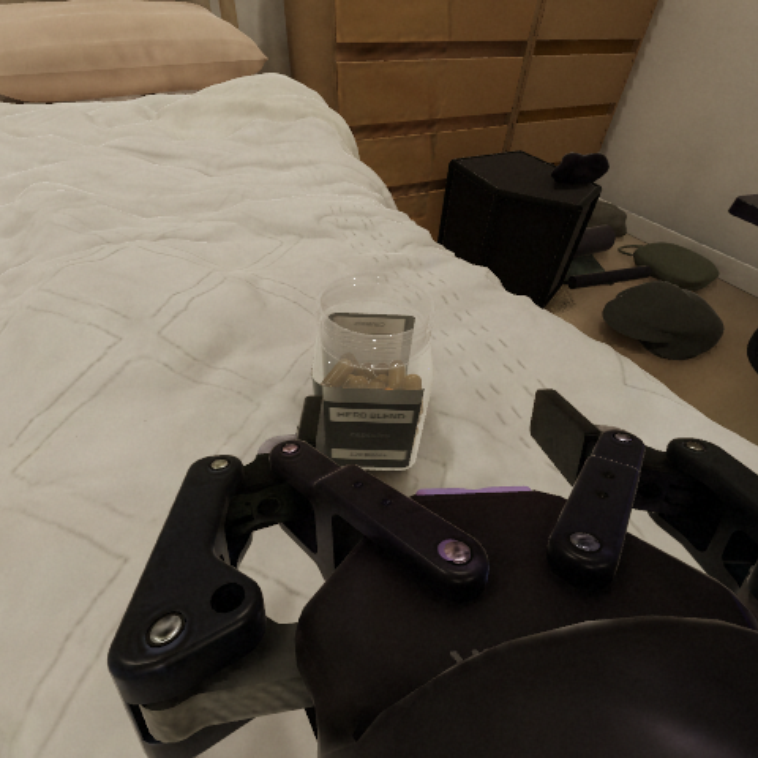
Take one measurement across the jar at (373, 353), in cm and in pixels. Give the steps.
True span ≈ 12.2 cm
Edges: (368, 468), (377, 271)
Span in pixels = √((377 - 368)² + (468 - 271)²) = 197 px
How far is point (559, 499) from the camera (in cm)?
9.6
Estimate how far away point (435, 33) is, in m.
1.353
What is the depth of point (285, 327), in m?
0.336
